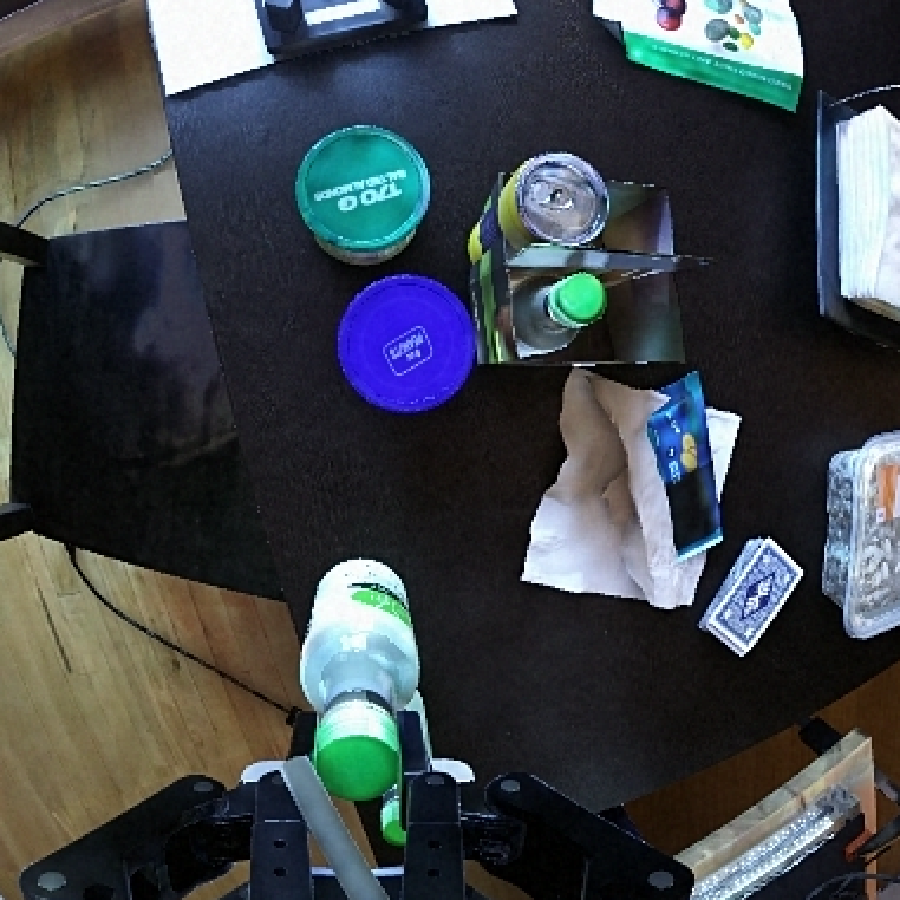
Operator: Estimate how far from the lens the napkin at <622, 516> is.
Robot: 17.6 inches.
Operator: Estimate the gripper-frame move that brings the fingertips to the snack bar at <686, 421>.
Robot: 10.1 inches right, 3.6 inches up, 10.1 inches forward.
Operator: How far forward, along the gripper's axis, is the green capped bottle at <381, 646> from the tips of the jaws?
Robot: 1.6 inches.
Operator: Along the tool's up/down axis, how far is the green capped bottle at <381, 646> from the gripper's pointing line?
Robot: 0.6 inches up.
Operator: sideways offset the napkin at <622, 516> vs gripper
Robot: 8.2 inches right.
